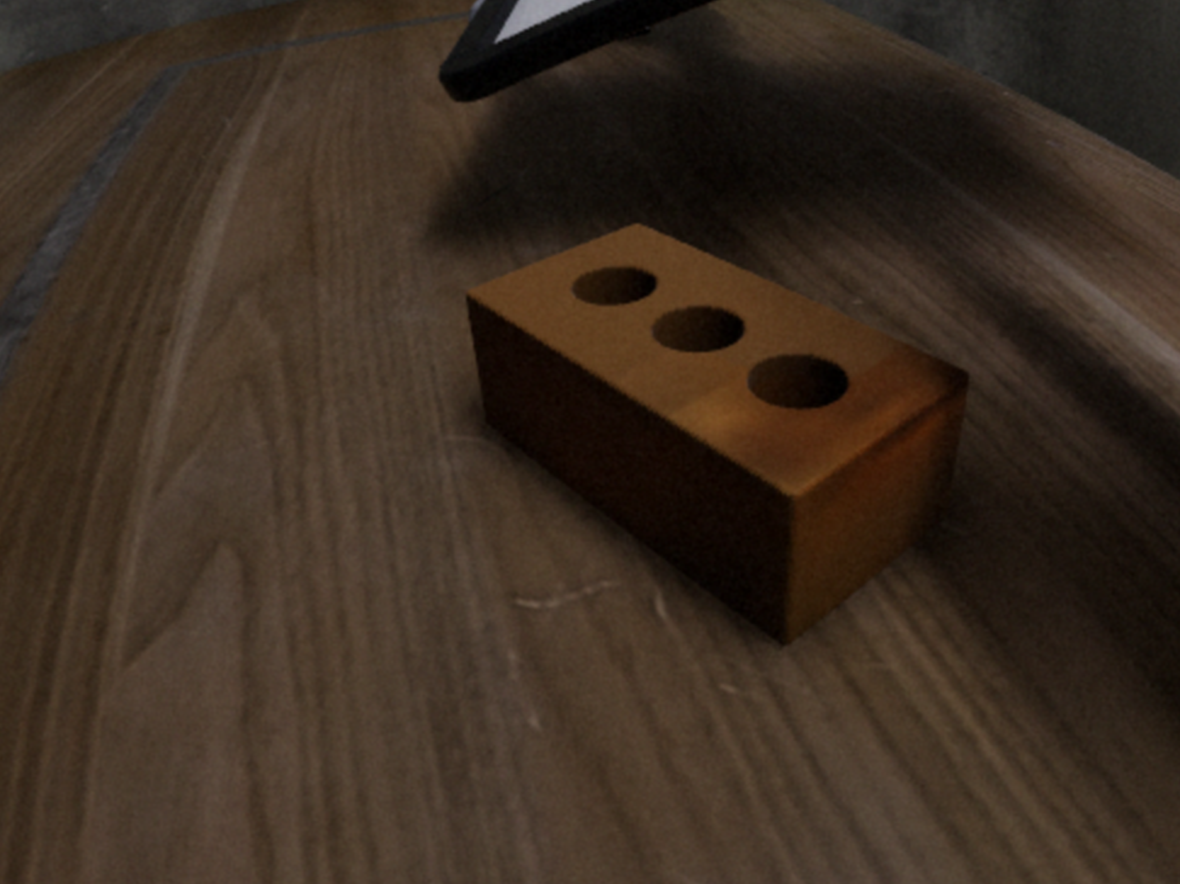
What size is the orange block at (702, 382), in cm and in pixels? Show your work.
True span ≈ 10.6 cm
Edges: (538, 262), (917, 540)
Span in pixels = √((917 - 538)² + (540 - 262)²) = 470 px
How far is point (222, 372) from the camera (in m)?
0.256
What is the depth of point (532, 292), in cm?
21.1
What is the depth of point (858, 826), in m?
0.143
